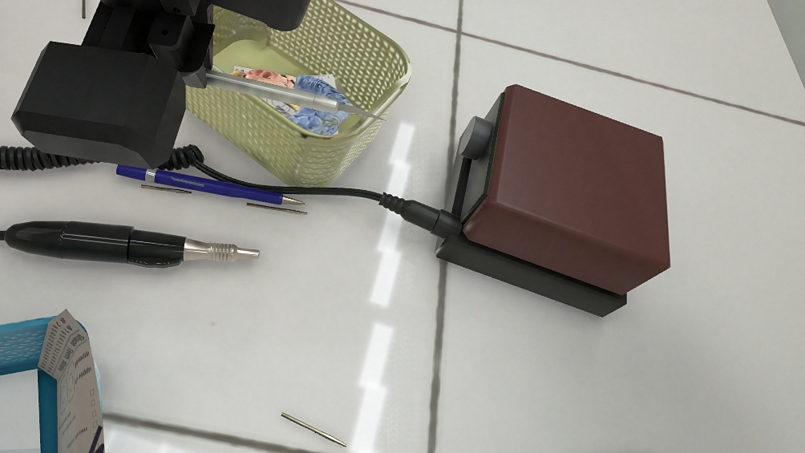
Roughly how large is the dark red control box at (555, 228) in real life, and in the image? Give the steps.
Physical span ≈ 15.2 cm
Endpoints: (532, 292), (597, 113)
Apparent span = √((597 − 532)² + (292 − 113)²) = 190 px
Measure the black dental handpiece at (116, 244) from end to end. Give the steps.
Physical span ≈ 17.1 cm
Endpoints: (4, 233), (258, 258)
Apparent span = √((258 − 4)² + (258 − 233)²) = 255 px
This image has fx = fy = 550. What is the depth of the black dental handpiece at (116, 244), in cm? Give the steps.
Depth = focal length × physical span ÷ apparent span = 550 × 17.1 ÷ 255 = 36.9 cm
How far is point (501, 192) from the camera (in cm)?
38.3
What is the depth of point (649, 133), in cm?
44.3
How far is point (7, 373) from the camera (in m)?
0.345
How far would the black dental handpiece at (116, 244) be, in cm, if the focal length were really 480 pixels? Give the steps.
Depth = focal length × physical span ÷ apparent span = 480 × 17.1 ÷ 255 = 32.2 cm
